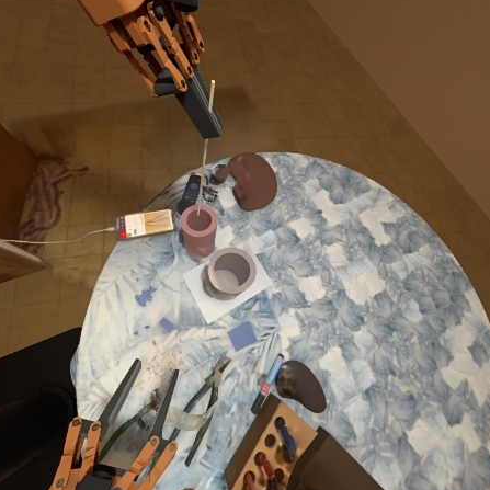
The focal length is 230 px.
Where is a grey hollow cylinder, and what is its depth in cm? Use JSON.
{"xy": [230, 263], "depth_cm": 58.9}
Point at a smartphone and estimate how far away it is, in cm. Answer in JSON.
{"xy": [132, 226], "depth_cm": 64.6}
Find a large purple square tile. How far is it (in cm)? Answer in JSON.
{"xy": [238, 340], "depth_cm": 59.2}
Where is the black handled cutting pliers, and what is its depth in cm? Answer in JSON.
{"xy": [215, 380], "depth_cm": 53.5}
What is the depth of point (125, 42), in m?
0.17
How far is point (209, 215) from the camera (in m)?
0.53
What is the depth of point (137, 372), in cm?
29.0
